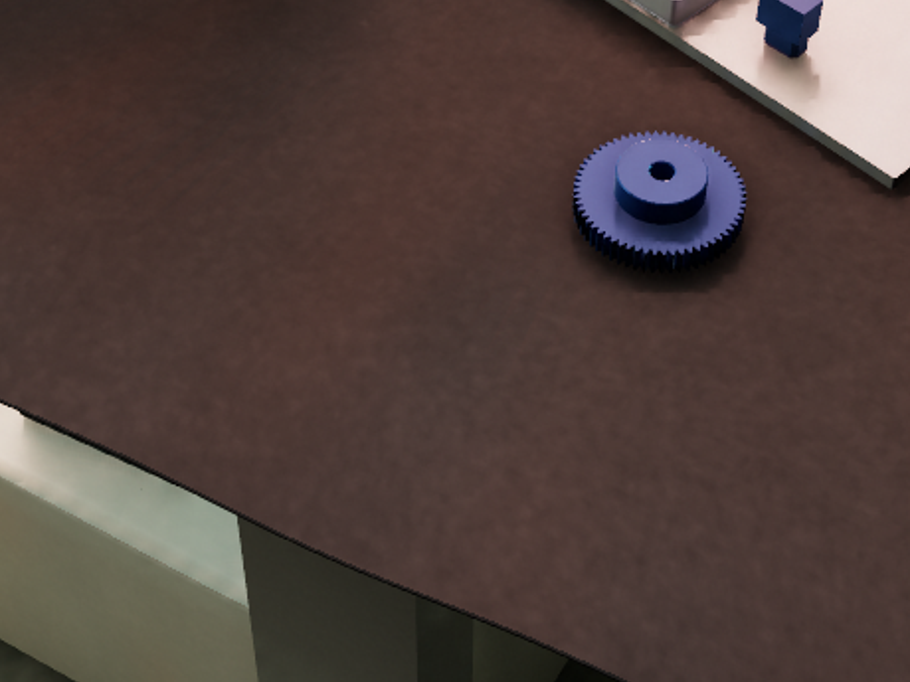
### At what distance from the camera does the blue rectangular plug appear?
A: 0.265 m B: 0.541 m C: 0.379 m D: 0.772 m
D

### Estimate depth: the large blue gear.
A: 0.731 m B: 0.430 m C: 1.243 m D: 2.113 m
A

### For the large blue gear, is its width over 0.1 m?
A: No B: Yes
A

